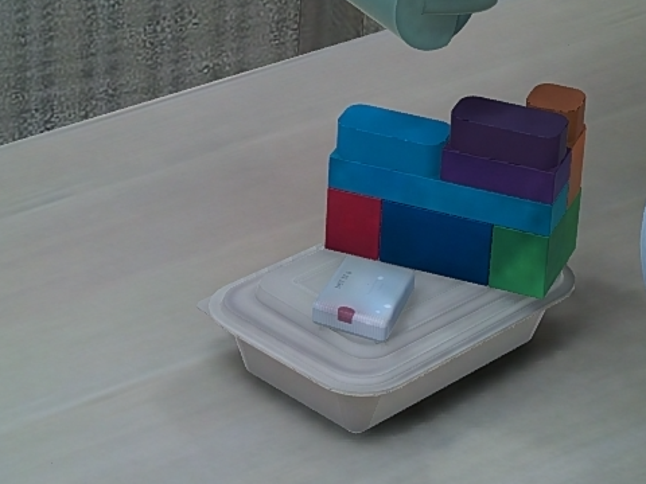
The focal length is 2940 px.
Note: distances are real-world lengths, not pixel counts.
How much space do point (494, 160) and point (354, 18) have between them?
125.5 cm

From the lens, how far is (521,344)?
1.635m

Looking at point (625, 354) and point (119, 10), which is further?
point (119, 10)

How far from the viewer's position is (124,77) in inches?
108.65

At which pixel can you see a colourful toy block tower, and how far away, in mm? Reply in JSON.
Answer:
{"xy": [423, 180], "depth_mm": 1565}

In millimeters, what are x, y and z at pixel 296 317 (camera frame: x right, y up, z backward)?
(-14, -40, -1555)

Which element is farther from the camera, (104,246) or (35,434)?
(104,246)

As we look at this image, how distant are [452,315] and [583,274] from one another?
16.4 cm

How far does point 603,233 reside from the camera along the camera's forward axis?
1.746 m

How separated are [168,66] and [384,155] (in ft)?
4.005

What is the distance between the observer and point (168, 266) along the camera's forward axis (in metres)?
1.692

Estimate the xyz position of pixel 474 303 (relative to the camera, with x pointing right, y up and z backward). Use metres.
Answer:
(0.081, -0.033, -1.573)

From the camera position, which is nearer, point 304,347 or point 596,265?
point 304,347

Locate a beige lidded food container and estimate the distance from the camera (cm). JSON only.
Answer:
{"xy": [335, 402], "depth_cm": 153.9}

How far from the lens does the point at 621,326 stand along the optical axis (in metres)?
1.656

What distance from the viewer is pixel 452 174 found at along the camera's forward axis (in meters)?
1.556

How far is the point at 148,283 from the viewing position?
5.497 ft

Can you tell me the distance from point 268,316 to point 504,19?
49.5cm

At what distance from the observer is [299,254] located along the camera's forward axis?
162.7cm
